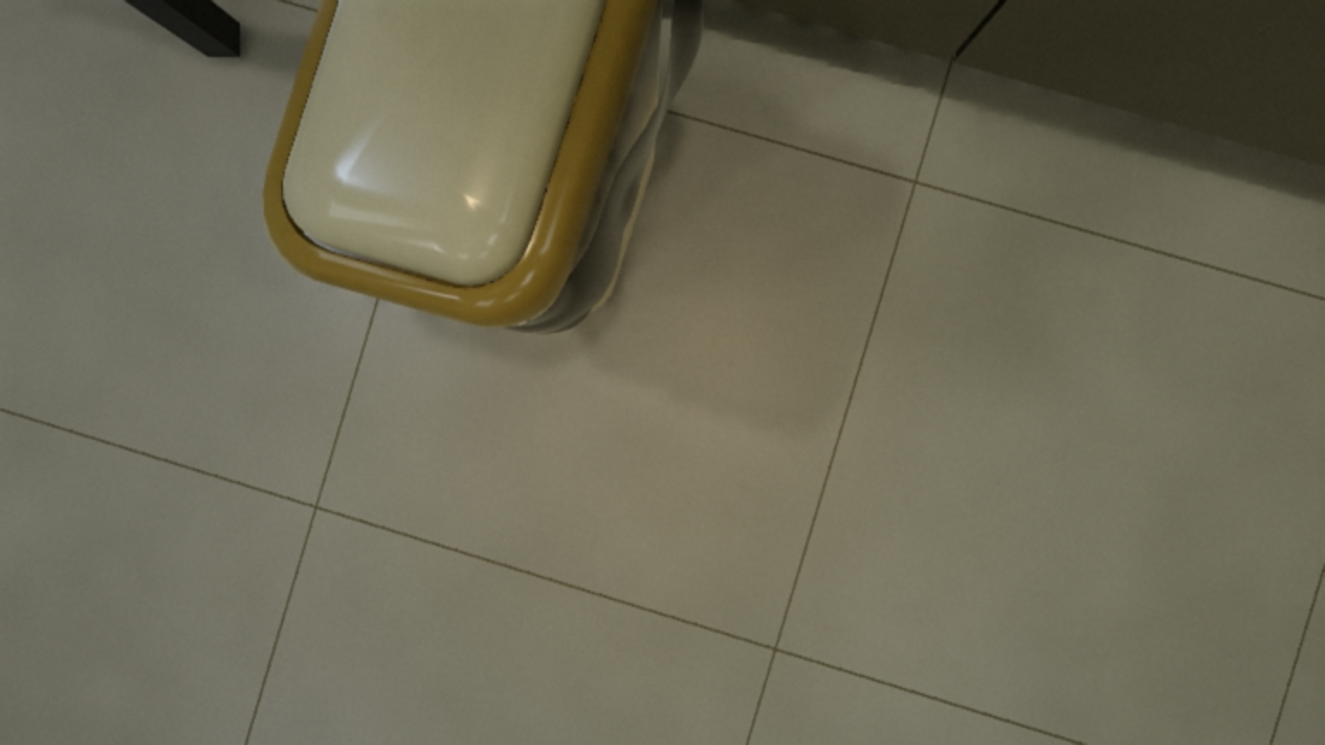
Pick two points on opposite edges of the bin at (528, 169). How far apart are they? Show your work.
Actual span ≈ 24.7 cm
Edges: (295, 78), (646, 181)
Span in the image = sqrt((646 - 295)^2 + (181 - 78)^2) = 366 px
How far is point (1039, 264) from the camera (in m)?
0.793
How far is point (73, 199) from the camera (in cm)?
82.8
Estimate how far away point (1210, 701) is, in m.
0.785
